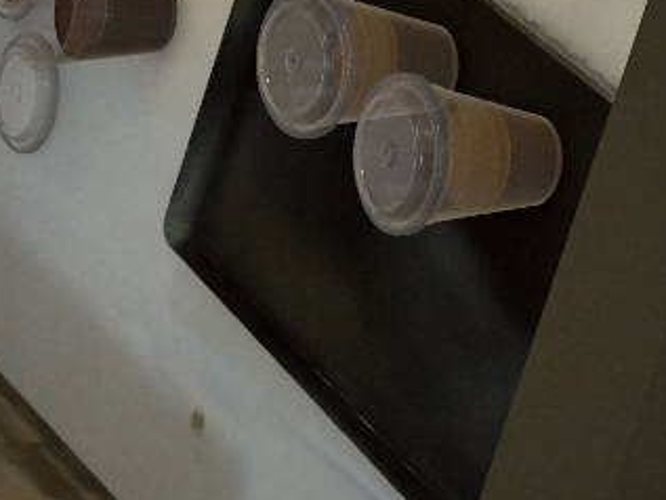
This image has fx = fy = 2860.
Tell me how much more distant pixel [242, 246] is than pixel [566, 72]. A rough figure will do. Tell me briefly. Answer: Depth-wise, pixel [242, 246] exceeds pixel [566, 72] by 0.3 metres.
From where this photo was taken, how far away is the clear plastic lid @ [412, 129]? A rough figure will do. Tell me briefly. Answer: The camera is separated from the clear plastic lid @ [412, 129] by 1.6 metres.
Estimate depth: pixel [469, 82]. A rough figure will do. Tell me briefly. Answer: Relative to the camera, pixel [469, 82] sits at a depth of 1.8 metres.
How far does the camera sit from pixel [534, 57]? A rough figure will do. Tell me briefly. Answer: The z-distance from the camera to pixel [534, 57] is 1.7 metres.
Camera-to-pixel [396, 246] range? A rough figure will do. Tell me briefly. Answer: Along the camera's viewing axis, pixel [396, 246] is 1.8 metres out.
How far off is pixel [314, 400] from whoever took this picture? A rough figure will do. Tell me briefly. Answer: Pixel [314, 400] appears at a camera distance of 1.9 metres.
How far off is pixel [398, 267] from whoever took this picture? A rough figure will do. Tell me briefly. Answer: From the lens, pixel [398, 267] is about 1.8 metres away.
